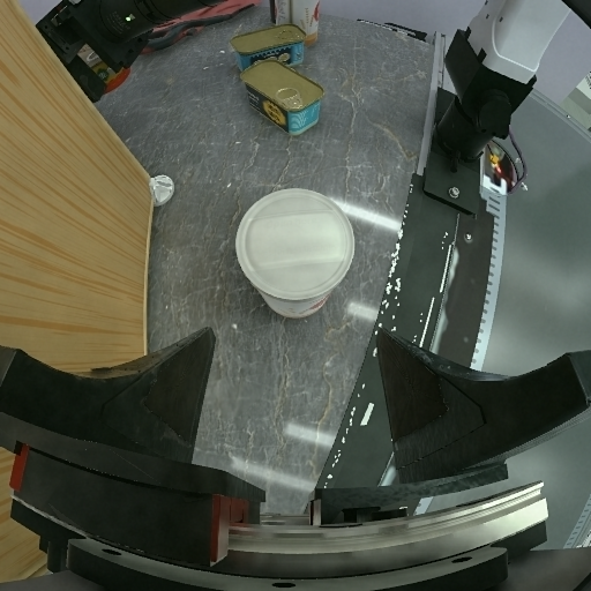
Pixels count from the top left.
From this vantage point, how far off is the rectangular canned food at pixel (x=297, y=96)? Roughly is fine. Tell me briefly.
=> Estimated at 26 cm.
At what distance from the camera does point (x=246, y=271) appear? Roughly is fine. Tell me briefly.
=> The depth is 15 cm.
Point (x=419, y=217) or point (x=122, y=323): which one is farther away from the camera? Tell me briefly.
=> My answer is point (x=419, y=217).
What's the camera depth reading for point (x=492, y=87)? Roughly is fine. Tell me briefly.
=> The depth is 17 cm.
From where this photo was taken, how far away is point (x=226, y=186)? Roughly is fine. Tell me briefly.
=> That's 29 cm.
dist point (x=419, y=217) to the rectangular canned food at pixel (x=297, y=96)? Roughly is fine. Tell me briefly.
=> I'd say 18 cm.
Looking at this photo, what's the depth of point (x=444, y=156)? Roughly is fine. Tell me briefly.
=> About 29 cm.
